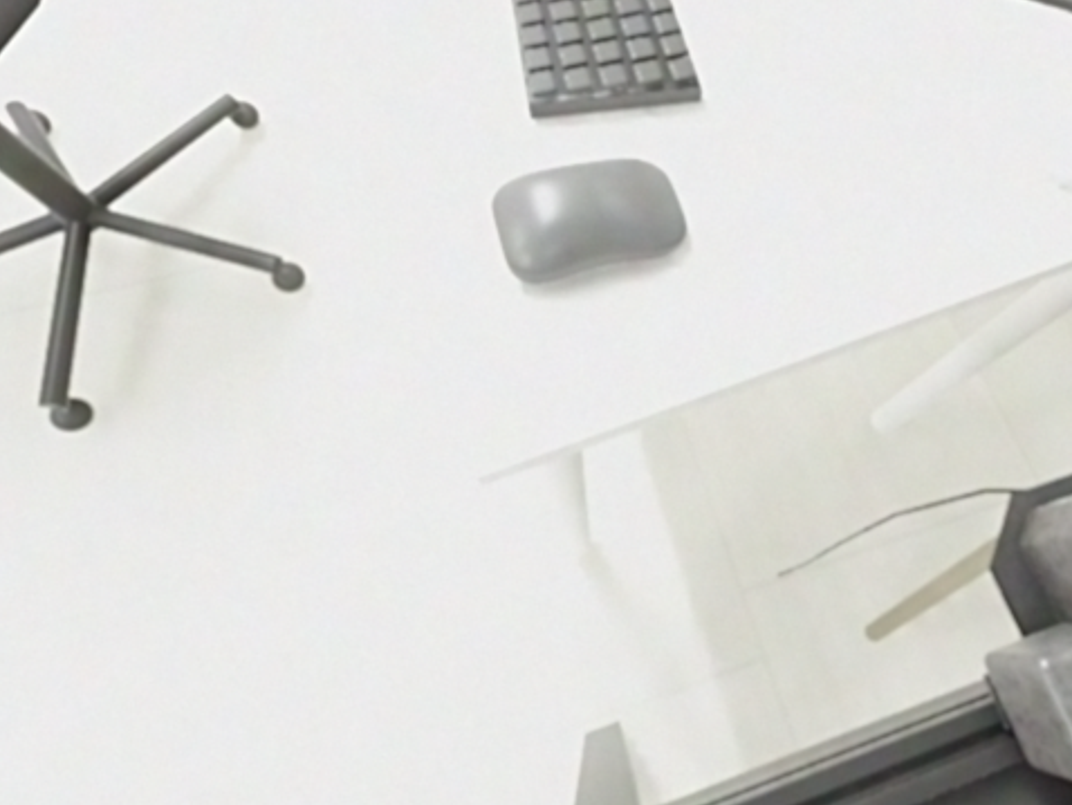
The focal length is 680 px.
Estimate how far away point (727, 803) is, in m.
0.231
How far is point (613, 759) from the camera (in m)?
0.644
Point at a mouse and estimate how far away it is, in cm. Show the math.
Location: (608, 200)
Edges: (495, 236), (678, 195)
Size in the image = sqrt((678 - 495)^2 + (236 - 195)^2) = 188 px
True size ≈ 9.6 cm
Depth = focal length * true size / size in the image = 680 * 9.6 / 188 = 34.7 cm
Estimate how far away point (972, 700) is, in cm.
25.7
